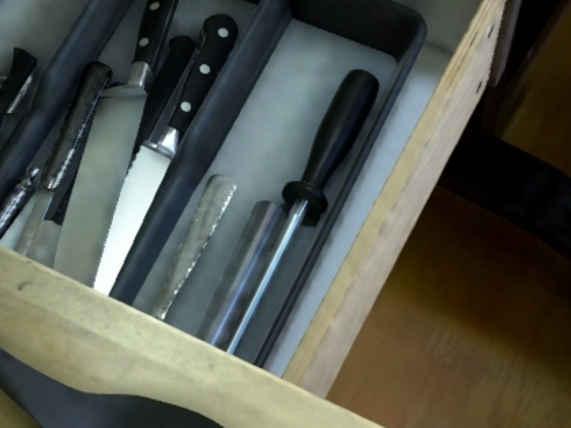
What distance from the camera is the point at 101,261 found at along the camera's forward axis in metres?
1.065

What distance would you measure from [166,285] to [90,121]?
144mm

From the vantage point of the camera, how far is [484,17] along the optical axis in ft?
3.536

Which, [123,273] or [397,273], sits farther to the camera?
[397,273]

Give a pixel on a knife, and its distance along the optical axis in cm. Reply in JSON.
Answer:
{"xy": [76, 263], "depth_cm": 104.8}

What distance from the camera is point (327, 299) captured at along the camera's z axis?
3.197ft

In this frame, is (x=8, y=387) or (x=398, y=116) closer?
(x=8, y=387)

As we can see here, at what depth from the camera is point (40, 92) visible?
1119 millimetres

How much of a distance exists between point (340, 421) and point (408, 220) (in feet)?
0.935

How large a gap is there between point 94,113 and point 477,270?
83.5cm

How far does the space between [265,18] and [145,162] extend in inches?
5.36

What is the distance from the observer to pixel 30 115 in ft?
3.681

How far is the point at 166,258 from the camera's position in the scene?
1.085 metres

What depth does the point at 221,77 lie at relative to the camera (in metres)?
1.119

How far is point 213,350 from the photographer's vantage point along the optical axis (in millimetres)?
851

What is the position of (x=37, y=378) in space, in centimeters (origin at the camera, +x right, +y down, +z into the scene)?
(-12.4, 8.2, 82.4)

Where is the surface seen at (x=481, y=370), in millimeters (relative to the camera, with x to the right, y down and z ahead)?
(216, 171, 1825)

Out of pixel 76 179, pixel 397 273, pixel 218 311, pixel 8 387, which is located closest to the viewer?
pixel 8 387

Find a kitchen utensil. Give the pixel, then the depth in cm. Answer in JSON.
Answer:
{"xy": [269, 225], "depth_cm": 107.4}

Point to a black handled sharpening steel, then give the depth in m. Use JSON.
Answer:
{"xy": [333, 126], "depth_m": 1.106}
